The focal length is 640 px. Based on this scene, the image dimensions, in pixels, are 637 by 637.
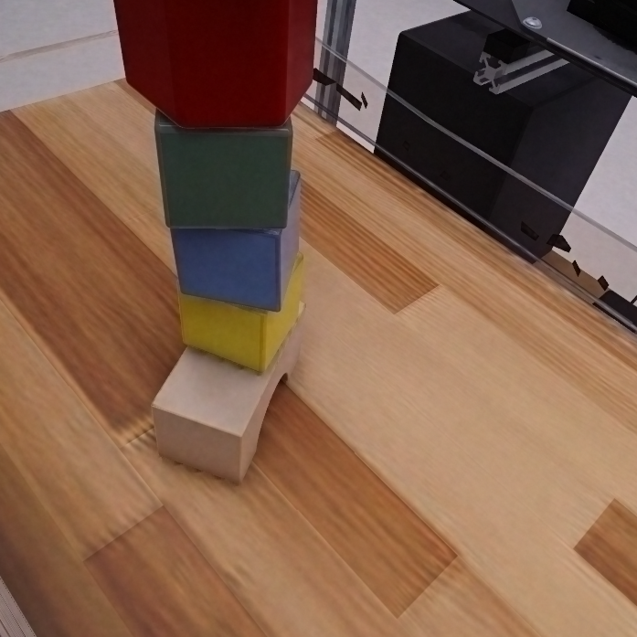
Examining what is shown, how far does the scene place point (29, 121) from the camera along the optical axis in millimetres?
329

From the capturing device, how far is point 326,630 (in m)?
0.18

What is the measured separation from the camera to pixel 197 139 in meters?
0.14

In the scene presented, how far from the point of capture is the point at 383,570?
0.640ft

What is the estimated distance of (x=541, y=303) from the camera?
0.28 meters

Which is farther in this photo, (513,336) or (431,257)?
(431,257)

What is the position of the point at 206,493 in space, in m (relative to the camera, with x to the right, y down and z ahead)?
(-0.036, 0.056, 0.205)

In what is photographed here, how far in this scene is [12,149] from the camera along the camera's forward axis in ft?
1.02

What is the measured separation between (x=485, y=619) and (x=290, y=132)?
0.15 meters

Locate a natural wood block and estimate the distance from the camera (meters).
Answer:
(207,403), 0.192 meters

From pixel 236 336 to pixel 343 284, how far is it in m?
0.09

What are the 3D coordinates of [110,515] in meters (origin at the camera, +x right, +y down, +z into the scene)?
(-0.064, 0.061, 0.197)

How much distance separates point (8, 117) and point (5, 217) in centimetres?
8.1

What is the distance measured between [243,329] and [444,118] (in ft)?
1.64

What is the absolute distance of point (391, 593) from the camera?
19.1cm

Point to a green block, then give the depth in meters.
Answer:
(251, 175), 0.146 meters

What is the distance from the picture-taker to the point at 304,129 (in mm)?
356

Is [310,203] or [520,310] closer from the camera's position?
[520,310]

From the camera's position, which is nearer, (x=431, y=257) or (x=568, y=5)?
(x=431, y=257)
